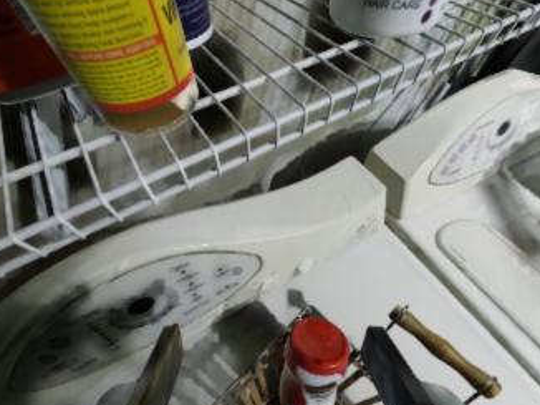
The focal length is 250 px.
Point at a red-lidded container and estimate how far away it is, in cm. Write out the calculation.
Position in the image: (297, 390)
Edges: (281, 378), (336, 399)
Size in the image = √((336 - 281)² + (399 - 378)²) = 59 px
Physical size ≈ 6.5 cm
Distance from the camera = focal length × physical size / size in the image = 250 × 6.5 / 59 = 27.5 cm
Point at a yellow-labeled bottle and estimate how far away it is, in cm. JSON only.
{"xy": [131, 77], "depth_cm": 13.0}
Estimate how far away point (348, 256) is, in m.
0.454
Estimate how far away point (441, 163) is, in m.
0.440
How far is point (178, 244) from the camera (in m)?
0.312
